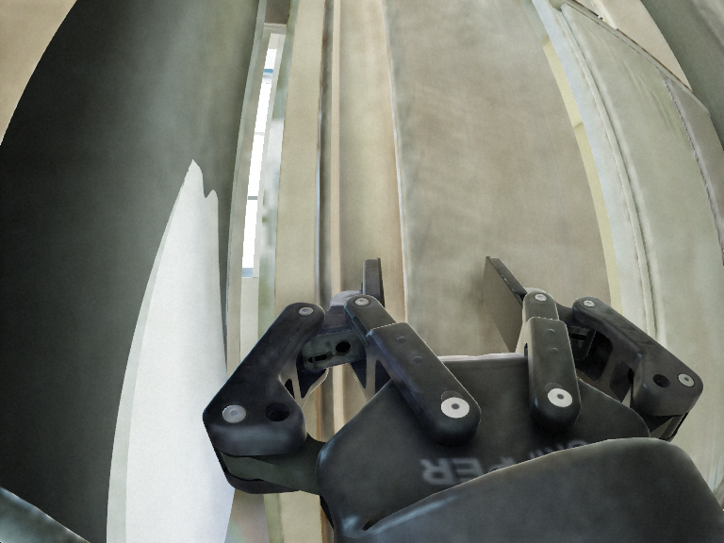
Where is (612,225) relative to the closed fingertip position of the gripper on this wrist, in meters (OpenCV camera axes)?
(0.169, -0.038, 0.078)

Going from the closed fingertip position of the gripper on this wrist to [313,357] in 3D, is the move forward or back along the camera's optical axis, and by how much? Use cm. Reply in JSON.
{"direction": "back", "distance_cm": 5.1}

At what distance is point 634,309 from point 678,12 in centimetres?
78.7

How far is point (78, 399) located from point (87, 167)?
0.133 m

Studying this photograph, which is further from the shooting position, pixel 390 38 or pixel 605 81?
pixel 605 81

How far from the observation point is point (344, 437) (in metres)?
0.074

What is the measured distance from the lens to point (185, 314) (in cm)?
45.4

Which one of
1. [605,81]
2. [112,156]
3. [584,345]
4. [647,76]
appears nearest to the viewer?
[584,345]

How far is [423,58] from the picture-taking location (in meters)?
0.212

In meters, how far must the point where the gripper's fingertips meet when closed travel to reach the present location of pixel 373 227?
0.040

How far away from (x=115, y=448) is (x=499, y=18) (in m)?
0.461

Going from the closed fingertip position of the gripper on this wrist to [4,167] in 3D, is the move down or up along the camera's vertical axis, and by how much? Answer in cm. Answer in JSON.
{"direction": "up", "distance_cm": 4.1}

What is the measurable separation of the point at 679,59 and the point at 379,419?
910 millimetres

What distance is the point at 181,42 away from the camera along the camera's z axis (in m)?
0.306

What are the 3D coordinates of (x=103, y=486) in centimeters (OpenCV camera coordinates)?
(-16.7, 13.9, 16.8)

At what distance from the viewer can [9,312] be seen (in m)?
0.100

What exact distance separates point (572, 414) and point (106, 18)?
27.2cm

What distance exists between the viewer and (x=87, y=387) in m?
0.171

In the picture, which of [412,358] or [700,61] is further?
[700,61]

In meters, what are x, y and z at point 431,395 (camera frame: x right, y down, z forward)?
(0.015, 0.027, 0.076)

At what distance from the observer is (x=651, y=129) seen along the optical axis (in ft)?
0.960

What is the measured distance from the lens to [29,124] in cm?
10.1

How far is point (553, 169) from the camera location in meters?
0.225

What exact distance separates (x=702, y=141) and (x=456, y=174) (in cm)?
51.7

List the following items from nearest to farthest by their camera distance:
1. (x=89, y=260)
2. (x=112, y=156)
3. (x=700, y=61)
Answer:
(x=89, y=260) < (x=112, y=156) < (x=700, y=61)

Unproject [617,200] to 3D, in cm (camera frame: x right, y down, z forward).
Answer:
(20.4, -5.7, 24.3)

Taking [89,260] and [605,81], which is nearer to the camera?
[89,260]
